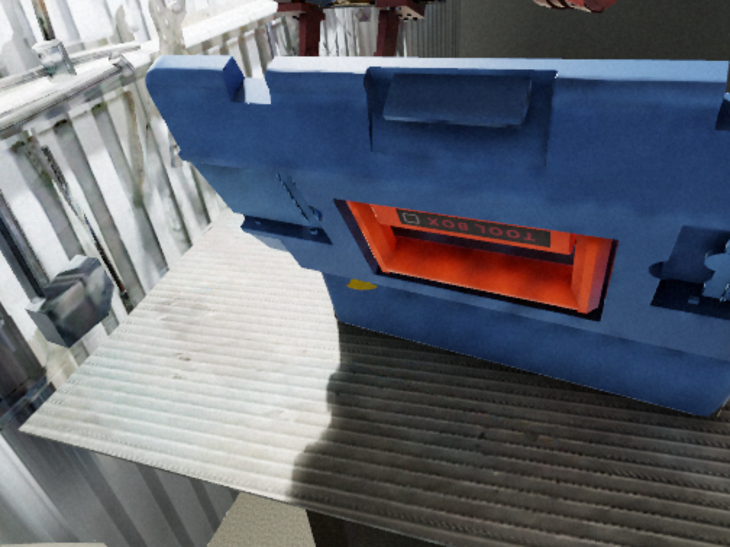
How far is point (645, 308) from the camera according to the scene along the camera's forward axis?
0.250 m

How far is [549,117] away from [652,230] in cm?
6.0

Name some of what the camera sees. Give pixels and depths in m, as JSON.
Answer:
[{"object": "blue plastic toolbox", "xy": [470, 180], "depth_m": 0.216}]

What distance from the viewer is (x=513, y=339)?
15.45 inches

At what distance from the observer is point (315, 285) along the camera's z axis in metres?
0.539

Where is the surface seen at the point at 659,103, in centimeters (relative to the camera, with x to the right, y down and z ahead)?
(9.7, -5.6, 16.9)

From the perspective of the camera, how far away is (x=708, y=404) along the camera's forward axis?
1.144 feet

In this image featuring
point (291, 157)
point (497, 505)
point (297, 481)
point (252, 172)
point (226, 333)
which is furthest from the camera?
point (226, 333)

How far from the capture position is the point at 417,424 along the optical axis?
379 mm

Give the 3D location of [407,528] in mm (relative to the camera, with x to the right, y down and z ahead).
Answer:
(26, 158, 315)

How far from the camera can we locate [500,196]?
0.702 ft

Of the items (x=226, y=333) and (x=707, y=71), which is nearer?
(x=707, y=71)

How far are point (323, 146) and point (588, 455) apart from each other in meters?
0.271

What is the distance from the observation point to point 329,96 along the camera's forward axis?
8.81 inches

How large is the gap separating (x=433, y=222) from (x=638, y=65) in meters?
0.112

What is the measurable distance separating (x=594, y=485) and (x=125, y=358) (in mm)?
399

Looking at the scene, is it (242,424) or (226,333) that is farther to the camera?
(226,333)

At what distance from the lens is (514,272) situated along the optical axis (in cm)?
28.2
